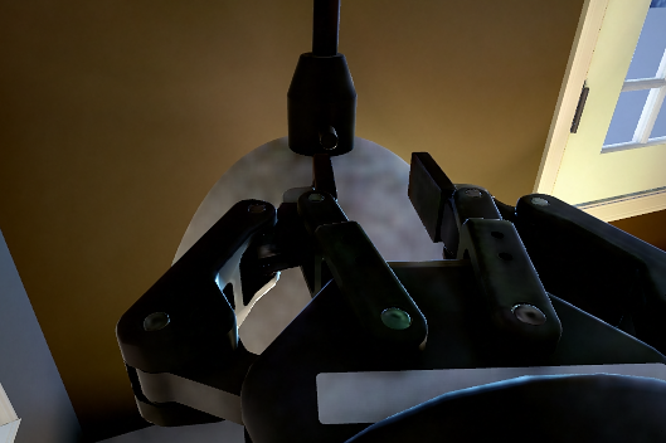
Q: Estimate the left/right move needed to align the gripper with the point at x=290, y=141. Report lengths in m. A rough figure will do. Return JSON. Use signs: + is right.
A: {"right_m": -0.04}
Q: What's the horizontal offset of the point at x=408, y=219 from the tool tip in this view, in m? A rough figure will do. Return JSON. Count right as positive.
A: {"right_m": 0.04}
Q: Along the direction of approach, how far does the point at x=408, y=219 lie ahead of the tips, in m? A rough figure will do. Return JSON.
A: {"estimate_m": 0.05}
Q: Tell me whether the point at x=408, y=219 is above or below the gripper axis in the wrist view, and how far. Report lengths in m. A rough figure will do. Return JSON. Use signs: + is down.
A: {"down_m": 0.06}
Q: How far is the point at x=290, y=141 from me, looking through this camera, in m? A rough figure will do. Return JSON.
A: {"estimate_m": 0.27}
